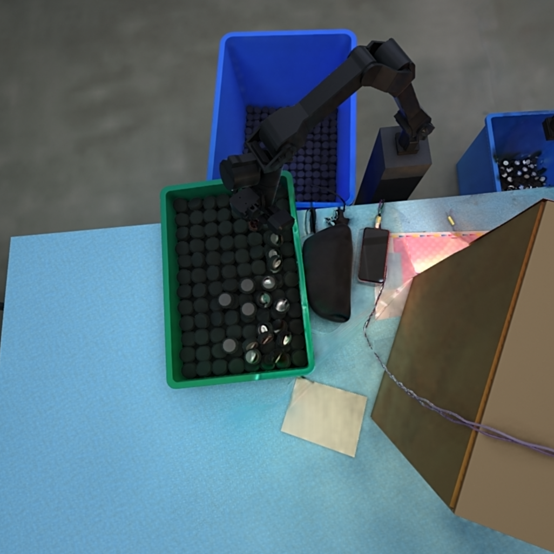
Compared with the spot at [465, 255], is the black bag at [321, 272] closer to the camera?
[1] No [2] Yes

[1]

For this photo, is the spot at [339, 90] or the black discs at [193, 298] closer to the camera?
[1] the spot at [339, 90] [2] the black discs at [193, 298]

[1]

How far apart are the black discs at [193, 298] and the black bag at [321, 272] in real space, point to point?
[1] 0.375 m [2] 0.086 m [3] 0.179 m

[1]

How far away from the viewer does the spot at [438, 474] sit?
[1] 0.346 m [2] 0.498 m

[1]

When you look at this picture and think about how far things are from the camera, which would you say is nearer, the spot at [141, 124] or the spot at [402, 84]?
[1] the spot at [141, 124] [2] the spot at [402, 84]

[2]

